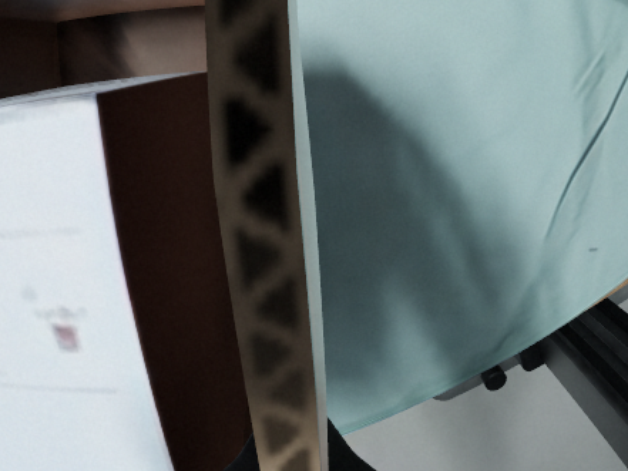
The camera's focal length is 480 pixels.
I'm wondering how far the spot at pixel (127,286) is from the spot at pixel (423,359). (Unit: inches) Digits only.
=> 12.3
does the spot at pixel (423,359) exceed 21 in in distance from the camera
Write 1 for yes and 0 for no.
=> 0
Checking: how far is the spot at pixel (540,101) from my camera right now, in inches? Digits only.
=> 11.5
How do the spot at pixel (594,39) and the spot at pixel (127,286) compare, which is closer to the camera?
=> spot at pixel (127,286)
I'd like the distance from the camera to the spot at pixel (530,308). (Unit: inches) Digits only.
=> 13.5
